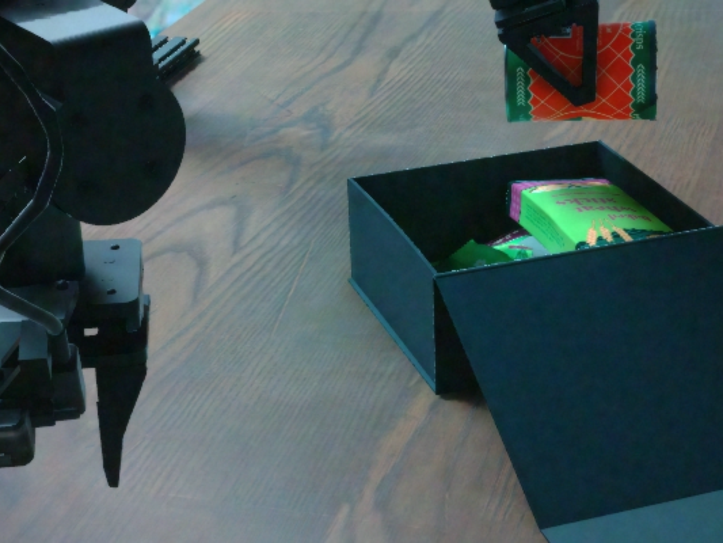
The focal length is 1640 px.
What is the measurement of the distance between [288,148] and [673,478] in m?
0.60

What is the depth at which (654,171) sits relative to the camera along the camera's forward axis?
4.463 feet

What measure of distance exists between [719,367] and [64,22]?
1.763ft

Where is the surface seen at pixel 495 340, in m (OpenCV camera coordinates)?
(0.079, 0.040, 0.971)

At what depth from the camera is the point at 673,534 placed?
885 millimetres

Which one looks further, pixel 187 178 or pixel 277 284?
pixel 187 178

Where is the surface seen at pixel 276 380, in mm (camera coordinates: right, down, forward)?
(-55, 70, 1056)

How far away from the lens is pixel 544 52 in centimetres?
110.5

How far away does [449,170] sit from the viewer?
46.32 inches

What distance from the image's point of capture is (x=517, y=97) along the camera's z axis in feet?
3.65

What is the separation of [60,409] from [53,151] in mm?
144

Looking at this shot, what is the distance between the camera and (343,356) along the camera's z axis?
1.08 metres

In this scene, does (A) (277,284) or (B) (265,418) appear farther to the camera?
(A) (277,284)

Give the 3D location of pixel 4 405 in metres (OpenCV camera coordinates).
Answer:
(-0.129, 0.048, 0.597)

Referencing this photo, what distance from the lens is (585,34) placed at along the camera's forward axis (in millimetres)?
1068

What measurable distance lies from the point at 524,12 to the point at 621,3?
2.562 ft

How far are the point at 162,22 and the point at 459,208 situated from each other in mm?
1013

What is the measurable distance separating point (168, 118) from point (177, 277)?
2.061 ft

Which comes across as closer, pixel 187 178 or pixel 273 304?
pixel 273 304

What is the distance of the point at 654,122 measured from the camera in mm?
1465

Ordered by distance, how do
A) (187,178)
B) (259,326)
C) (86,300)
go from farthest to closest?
(187,178)
(259,326)
(86,300)

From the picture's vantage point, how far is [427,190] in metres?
1.18

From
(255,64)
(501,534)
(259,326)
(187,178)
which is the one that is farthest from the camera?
(255,64)
